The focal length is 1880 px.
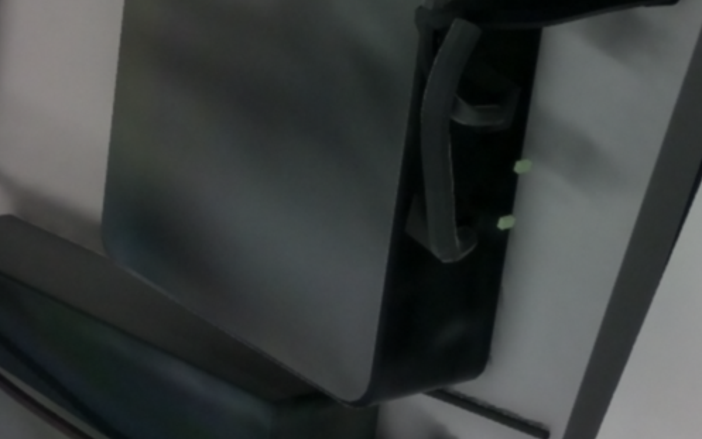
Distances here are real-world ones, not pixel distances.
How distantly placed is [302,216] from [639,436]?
0.13 meters

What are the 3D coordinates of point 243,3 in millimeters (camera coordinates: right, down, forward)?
(-34, -69, 602)

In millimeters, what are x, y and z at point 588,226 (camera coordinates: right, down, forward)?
(73, 2, 580)

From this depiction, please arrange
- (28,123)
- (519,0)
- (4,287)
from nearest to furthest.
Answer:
1. (519,0)
2. (4,287)
3. (28,123)

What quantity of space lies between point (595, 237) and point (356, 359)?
83 millimetres

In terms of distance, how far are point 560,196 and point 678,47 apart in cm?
6.6

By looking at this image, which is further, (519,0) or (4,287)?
(4,287)

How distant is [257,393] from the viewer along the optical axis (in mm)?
627

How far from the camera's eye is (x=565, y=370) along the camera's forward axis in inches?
23.36

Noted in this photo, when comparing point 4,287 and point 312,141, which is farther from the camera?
point 4,287

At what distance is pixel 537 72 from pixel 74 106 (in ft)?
0.82

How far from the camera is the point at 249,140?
607 millimetres

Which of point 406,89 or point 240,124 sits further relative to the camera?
point 240,124

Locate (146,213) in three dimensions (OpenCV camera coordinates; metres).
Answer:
(-0.071, -0.002, 0.651)

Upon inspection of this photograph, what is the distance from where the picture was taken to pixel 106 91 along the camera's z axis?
752mm

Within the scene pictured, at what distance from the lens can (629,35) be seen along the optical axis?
56.0 cm

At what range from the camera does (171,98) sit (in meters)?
0.63

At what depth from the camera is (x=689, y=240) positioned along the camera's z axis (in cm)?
50.8

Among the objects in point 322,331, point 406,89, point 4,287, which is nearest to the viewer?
point 406,89

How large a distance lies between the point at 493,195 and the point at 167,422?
0.15m

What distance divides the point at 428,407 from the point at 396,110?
0.418ft

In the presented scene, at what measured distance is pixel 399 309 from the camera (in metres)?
0.57

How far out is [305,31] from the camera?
0.58 metres
